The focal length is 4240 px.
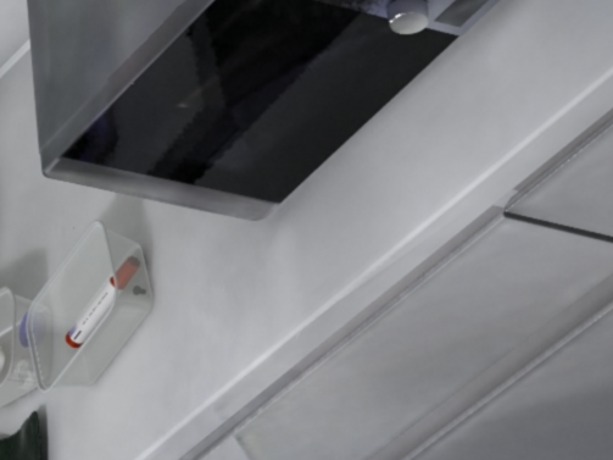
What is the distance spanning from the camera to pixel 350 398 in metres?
4.148

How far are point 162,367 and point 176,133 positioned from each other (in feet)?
1.239

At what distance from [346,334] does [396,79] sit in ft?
0.996

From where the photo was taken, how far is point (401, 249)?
152.85 inches

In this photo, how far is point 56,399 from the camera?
4.400m

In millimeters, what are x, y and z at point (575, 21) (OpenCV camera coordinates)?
(235, -182, 3696)

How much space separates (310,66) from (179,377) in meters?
0.468

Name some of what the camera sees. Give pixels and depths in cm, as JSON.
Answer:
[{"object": "drawer", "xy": [280, 447], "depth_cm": 423.0}, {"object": "clear rectangular container", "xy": [53, 369], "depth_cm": 434.1}]

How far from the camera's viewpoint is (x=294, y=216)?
13.288ft

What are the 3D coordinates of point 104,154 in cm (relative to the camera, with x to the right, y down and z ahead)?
(-18.8, -7.0, 393.2)

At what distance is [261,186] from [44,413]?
0.519 m

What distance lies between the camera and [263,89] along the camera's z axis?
152.24 inches

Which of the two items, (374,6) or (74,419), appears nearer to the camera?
(374,6)

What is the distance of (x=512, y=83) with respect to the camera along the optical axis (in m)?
3.765

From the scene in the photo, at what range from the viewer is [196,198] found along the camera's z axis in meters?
4.021

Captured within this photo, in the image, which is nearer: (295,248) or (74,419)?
(295,248)

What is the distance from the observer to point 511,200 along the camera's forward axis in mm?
3844
